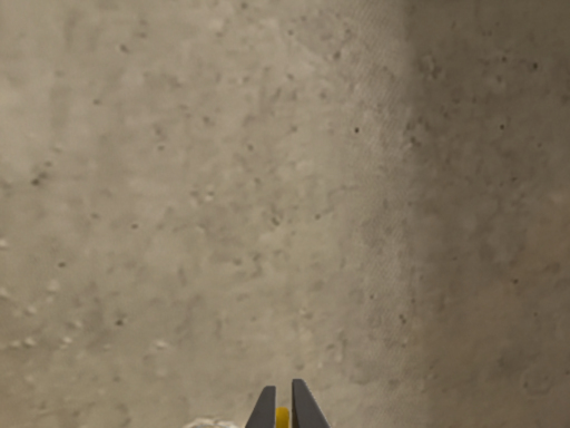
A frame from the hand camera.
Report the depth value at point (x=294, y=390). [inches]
3.7in
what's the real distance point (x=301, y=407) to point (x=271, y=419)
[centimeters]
0.7cm
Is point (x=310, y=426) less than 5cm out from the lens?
nope
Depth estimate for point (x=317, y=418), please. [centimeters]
8.0cm
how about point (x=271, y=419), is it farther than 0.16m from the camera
nope
